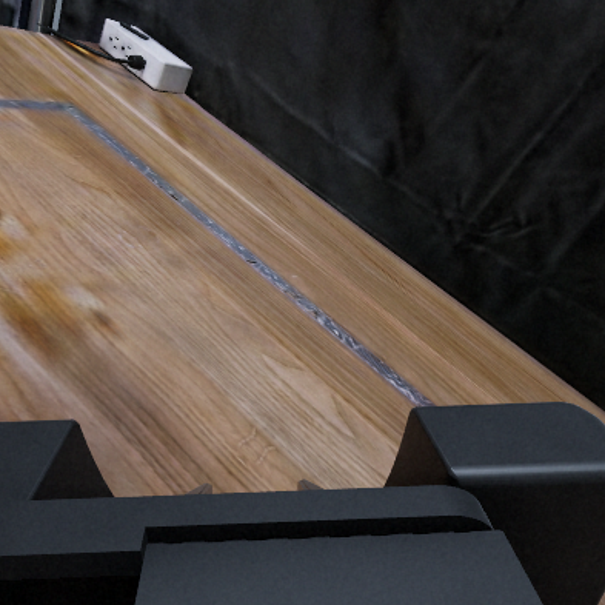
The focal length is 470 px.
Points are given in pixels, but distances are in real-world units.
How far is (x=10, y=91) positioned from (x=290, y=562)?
1.974ft

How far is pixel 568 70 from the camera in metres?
0.53

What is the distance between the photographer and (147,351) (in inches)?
12.22

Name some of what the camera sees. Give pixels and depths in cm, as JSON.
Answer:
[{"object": "white box", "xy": [150, 71], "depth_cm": 68.9}]

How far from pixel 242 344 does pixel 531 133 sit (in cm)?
42.6

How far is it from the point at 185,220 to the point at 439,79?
0.37 m

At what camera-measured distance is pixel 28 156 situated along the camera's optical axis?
408 millimetres

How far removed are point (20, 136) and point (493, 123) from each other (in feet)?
1.70

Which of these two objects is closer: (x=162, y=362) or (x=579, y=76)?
(x=162, y=362)

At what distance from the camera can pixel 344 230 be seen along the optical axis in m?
0.65

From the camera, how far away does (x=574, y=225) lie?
574 millimetres

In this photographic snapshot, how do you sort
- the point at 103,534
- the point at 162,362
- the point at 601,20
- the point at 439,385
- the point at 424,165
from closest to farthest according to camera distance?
the point at 103,534, the point at 162,362, the point at 439,385, the point at 601,20, the point at 424,165

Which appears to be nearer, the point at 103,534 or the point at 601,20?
the point at 103,534

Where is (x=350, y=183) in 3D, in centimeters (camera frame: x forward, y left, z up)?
(67.4, -6.3, 17.0)

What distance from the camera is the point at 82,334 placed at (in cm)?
29.2

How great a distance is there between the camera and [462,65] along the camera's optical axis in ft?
1.89

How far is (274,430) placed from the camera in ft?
1.05

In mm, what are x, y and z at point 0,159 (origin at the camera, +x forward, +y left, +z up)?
(384, 267, 126)
